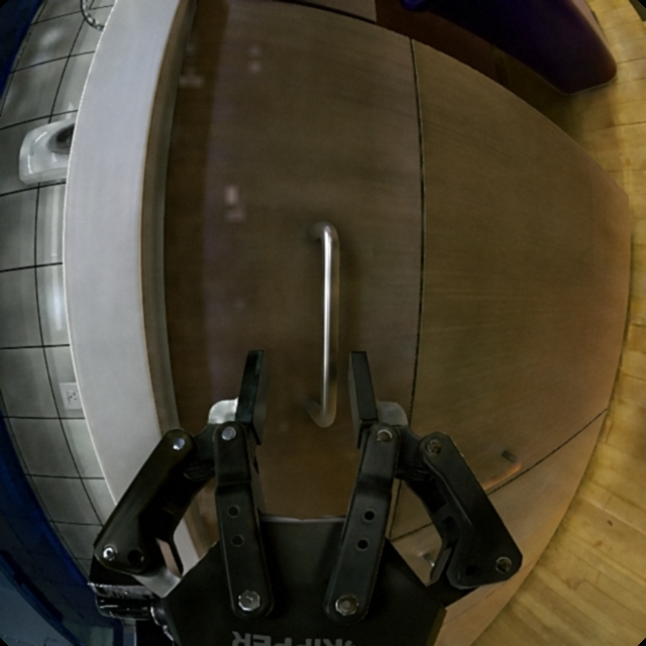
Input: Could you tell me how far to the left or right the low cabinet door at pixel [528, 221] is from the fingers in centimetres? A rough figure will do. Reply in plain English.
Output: Relative to the jaws, the side-to-side position of the low cabinet door at pixel [528, 221] is 19 centimetres to the right.
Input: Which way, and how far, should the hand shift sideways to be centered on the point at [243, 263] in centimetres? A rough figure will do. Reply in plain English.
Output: To line the gripper up with the point at [243, 263], it needs to move 3 centimetres to the left.
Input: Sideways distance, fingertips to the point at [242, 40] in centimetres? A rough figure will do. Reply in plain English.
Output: For the fingers to line up with the point at [242, 40], the hand should shift 4 centimetres to the left.
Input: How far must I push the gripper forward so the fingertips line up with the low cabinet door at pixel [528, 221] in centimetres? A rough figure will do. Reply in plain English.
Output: Along where the gripper points, the separation between its tips and the low cabinet door at pixel [528, 221] is 14 centimetres.
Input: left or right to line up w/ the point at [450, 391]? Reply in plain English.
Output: To bring the tool in line with the point at [450, 391], nudge it right.
